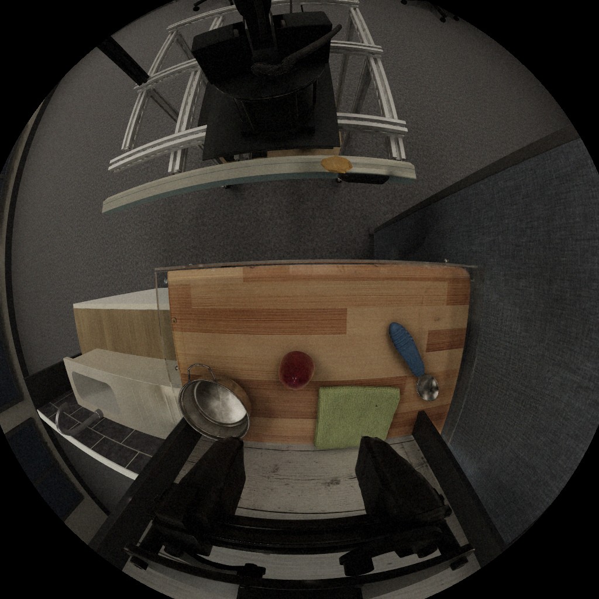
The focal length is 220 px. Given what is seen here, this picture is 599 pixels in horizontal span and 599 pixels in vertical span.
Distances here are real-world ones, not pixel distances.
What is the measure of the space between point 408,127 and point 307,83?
99.0 centimetres

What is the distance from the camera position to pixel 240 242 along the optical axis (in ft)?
2.735

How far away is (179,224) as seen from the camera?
2.725 ft

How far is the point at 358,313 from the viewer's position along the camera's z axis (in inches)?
9.80

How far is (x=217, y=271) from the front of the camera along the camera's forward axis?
0.248 metres

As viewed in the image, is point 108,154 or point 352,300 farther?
point 108,154

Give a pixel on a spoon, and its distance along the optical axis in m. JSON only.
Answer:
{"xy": [429, 394], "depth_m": 0.255}

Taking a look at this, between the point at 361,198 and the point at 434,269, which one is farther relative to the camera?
the point at 361,198

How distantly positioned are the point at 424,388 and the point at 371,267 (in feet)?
0.603

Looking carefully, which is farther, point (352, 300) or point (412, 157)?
point (412, 157)

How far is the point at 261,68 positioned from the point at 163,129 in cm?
118.5

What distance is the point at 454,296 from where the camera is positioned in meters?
0.241

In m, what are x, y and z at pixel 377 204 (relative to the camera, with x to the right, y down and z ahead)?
(0.308, -0.375, 0.792)

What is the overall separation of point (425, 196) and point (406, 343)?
2.741 ft

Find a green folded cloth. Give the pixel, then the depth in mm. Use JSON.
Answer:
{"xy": [365, 416], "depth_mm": 259}

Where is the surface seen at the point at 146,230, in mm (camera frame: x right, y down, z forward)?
(-712, -320, 839)

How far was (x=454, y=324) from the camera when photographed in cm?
24.6

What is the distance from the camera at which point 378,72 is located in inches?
8.49

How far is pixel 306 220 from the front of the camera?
813 mm

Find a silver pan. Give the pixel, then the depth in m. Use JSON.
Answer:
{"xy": [205, 403], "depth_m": 0.273}
